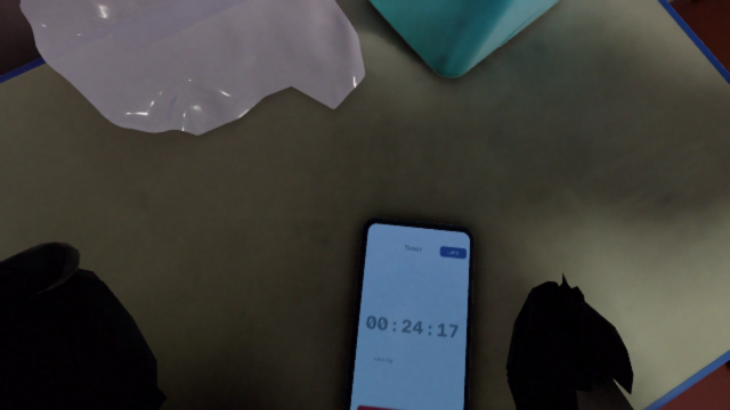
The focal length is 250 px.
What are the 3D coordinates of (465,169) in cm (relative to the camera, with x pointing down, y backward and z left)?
(-2.7, -19.3, -7.7)

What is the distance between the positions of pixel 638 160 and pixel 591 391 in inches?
9.12

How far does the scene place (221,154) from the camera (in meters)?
0.194

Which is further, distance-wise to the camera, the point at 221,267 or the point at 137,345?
the point at 221,267

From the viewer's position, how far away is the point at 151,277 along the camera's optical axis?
7.09 inches

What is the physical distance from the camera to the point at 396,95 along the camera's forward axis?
0.202 meters

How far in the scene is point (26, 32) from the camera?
0.194 m

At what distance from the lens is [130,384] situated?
0.226ft

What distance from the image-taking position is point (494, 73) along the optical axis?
20.5cm

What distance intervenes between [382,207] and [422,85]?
10.4cm

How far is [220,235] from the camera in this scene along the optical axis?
0.185 meters

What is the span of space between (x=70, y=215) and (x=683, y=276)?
447 mm

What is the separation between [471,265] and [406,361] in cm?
7.5

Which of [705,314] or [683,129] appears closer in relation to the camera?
[705,314]

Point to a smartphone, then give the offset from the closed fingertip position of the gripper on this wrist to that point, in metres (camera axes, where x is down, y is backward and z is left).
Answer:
[402,320], offset (0.054, -0.079, -0.036)

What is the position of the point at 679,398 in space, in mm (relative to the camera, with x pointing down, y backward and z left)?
(659, -864, -1071)

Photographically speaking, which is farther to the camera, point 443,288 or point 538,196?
point 538,196

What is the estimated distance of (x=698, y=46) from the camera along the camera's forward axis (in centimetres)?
20.9
